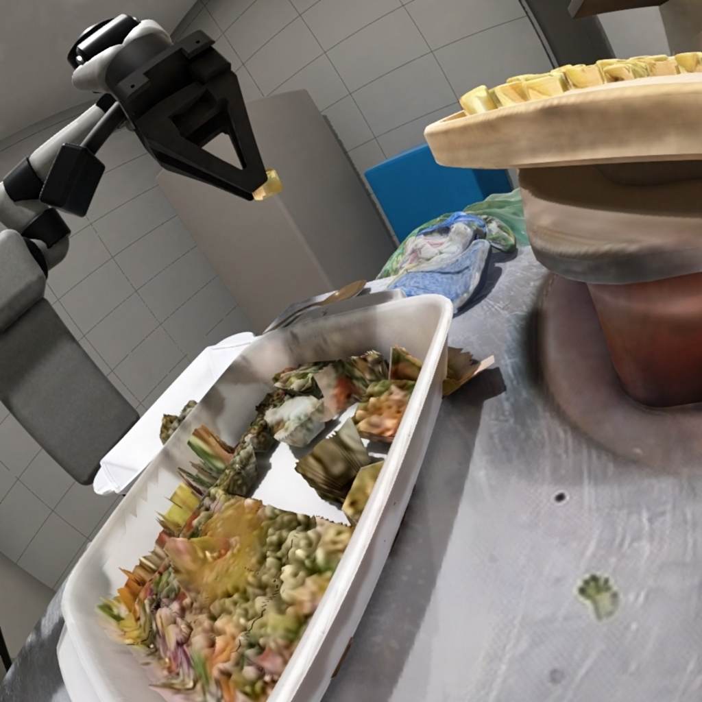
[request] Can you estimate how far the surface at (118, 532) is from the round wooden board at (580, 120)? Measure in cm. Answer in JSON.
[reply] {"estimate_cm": 29.1}
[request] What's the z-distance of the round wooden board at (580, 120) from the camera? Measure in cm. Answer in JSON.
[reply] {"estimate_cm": 5.1}
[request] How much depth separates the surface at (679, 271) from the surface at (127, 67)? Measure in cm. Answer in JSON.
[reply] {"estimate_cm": 7.4}
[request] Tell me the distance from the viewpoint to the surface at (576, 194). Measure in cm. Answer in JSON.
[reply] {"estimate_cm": 10.6}
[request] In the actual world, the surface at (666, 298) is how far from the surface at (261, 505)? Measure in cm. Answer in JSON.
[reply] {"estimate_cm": 20.5}
